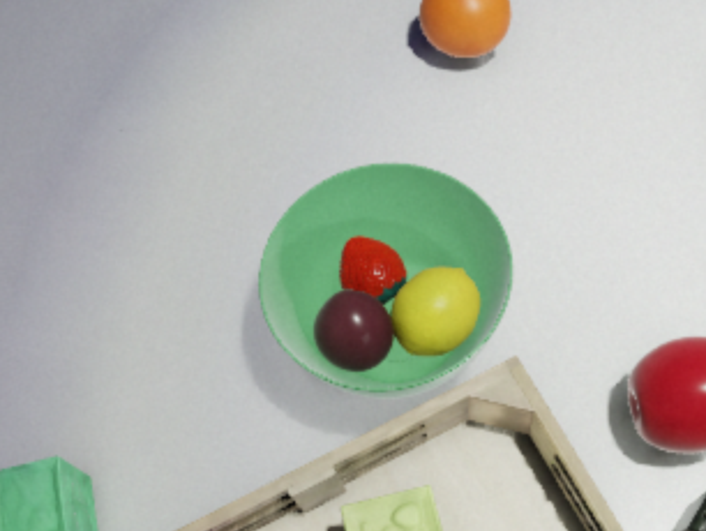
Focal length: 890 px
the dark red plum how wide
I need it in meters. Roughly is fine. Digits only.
0.05
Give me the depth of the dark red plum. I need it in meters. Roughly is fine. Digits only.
0.54
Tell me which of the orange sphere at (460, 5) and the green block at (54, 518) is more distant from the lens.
orange sphere
